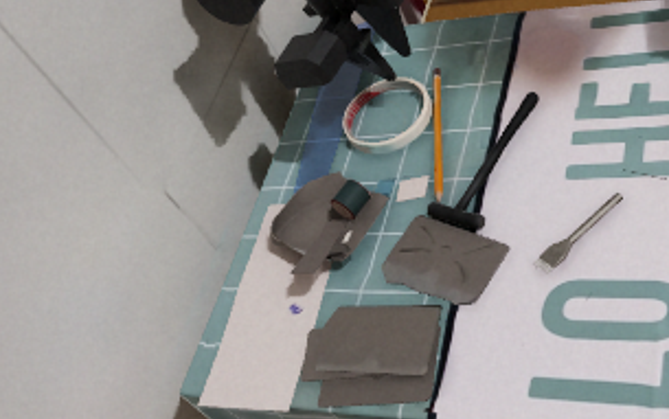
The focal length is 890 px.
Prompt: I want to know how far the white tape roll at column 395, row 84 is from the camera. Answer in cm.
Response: 87 cm

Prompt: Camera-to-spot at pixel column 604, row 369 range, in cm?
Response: 62 cm

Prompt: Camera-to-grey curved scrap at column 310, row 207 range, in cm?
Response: 82 cm

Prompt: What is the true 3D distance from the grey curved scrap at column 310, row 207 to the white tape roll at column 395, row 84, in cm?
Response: 15 cm

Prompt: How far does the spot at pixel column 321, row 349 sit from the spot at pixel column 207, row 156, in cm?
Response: 25 cm

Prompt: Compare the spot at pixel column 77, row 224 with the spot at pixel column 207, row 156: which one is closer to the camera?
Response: the spot at pixel column 77, row 224

